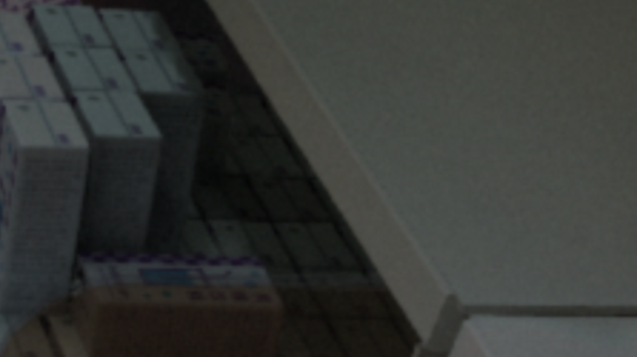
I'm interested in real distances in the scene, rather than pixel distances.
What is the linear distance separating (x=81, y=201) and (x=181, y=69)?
0.374ft

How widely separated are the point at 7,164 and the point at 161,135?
0.236 feet

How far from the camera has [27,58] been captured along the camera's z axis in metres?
1.50

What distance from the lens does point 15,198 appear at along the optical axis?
4.672 feet

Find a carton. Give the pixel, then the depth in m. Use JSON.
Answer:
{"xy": [52, 21], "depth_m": 1.546}

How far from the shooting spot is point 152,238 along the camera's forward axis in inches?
60.13

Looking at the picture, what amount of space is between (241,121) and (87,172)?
0.903 ft

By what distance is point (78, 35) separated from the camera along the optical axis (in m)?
1.54

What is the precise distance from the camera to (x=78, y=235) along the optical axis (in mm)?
1459

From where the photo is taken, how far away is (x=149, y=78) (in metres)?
1.50

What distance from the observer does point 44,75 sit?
148.5 cm

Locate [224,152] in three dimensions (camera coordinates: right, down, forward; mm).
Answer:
(-48, -13, 1621)

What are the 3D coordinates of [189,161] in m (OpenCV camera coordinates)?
(-0.062, -0.008, 1.514)

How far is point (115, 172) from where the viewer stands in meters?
1.45
